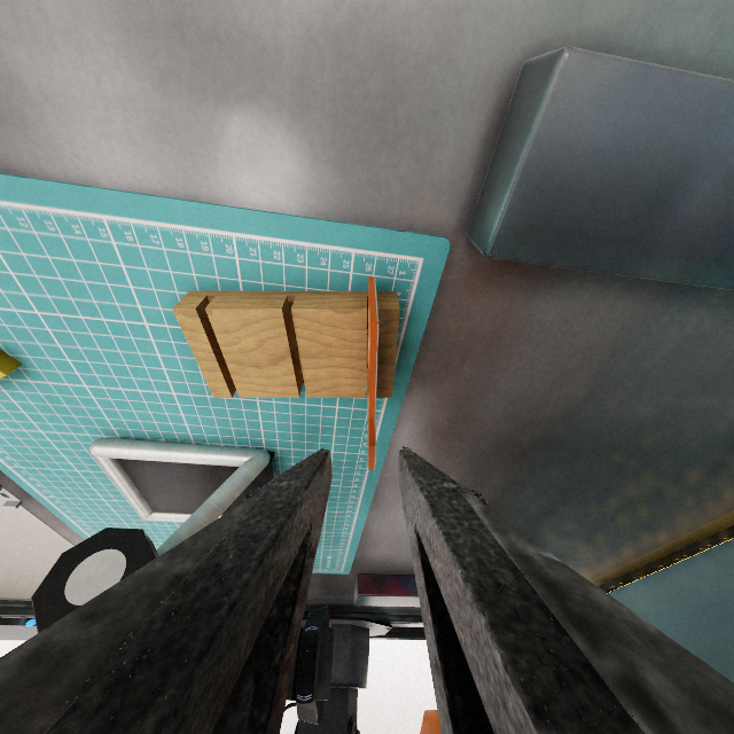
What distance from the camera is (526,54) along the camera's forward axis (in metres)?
0.09

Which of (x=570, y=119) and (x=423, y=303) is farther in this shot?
(x=423, y=303)

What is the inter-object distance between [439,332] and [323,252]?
0.07 meters

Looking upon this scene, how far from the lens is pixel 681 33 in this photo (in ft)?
0.29

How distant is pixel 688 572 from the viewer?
0.33 m

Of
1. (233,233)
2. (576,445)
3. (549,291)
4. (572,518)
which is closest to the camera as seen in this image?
(233,233)

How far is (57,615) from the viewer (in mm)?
114

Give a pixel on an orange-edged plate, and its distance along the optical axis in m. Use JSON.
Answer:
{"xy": [373, 365], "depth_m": 0.108}

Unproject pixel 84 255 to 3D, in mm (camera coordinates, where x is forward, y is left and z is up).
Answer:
(127, 121, 48)

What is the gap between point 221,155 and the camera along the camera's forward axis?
10.7cm

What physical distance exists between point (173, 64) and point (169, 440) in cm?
20.6

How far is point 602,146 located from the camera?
8.5cm

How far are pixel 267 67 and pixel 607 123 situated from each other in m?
0.10

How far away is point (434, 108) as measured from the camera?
9.9 cm

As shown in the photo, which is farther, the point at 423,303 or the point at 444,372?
the point at 444,372

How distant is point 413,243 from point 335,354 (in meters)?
0.06

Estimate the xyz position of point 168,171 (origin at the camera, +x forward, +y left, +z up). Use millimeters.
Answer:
(110, 74, 73)

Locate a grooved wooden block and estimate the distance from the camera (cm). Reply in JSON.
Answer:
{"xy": [254, 325], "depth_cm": 12.9}

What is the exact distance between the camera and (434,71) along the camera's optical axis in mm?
94
